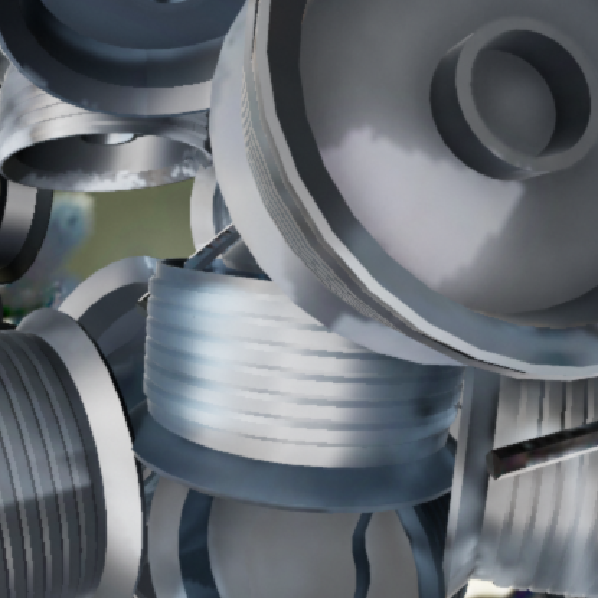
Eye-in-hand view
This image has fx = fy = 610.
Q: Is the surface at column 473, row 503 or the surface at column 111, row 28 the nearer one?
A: the surface at column 473, row 503
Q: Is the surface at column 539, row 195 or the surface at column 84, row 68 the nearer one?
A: the surface at column 539, row 195
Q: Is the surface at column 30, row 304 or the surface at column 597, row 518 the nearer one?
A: the surface at column 597, row 518
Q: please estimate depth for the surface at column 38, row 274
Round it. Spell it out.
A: twenty-three centimetres
